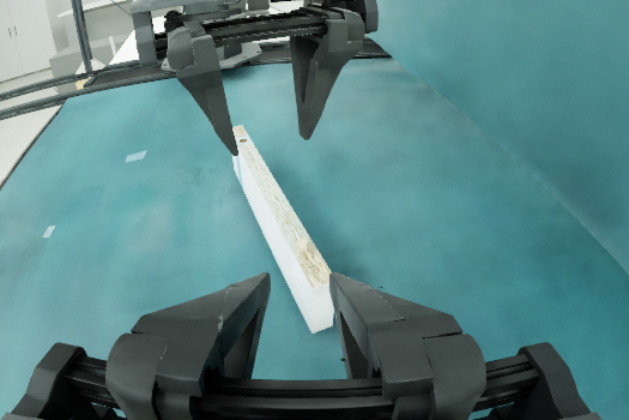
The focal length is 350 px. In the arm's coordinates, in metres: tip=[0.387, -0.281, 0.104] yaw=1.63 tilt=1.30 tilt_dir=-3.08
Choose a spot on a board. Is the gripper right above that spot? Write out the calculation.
Board: at (296, 267)
Where the gripper would land: (302, 363)
Offset right in the picture: about -0.003 m
Offset up in the picture: about 0.047 m
Picture right, in the arm's axes = (cos(yaw), sin(yaw)) = (cos(1.63), sin(1.63)) = (-0.059, 0.998)
Picture up, in the arm's axes = (-sin(yaw), cos(yaw)) = (-0.998, -0.059)
Move = offset right * picture right + offset up * picture up = -0.003 * (-0.059, 0.998) + 0.047 * (-0.998, -0.059) = (-0.047, -0.006) m
New position = tip + move = (0.387, -0.281) + (-0.047, -0.006) = (0.340, -0.287) m
Length of the move = sqrt((-0.047)^2 + (-0.006)^2) = 0.047 m
Lined up (within 0.02 m)? 0.047 >= 0.02, so no
